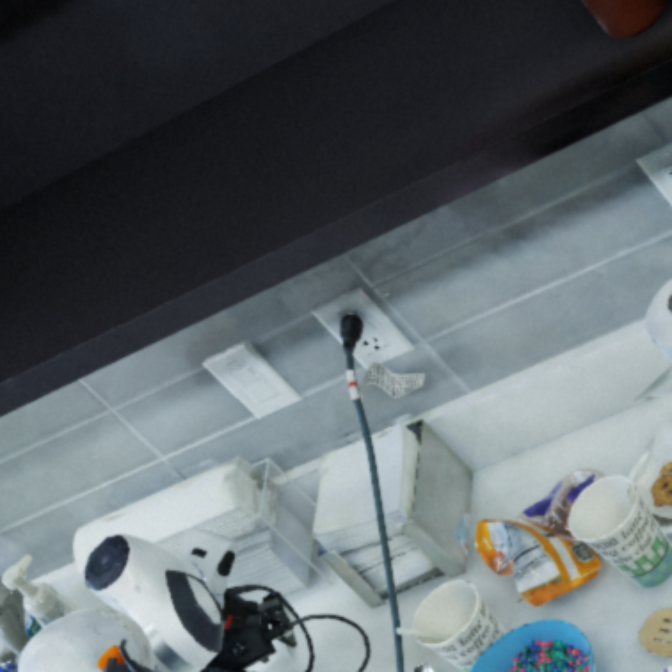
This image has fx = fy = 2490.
Estimate how far from the lens pixel (x=585, y=208) is. No need to be exact.
279 cm
Say the depth of pixel (x=31, y=555). No need to be exact.
331 cm
From this vantage point, how far off is the patterned paper cup at pixel (x=612, y=537)? No need to be exact.
269 cm
camera to pixel (x=91, y=480) distance pls
No need to be exact.
319 cm
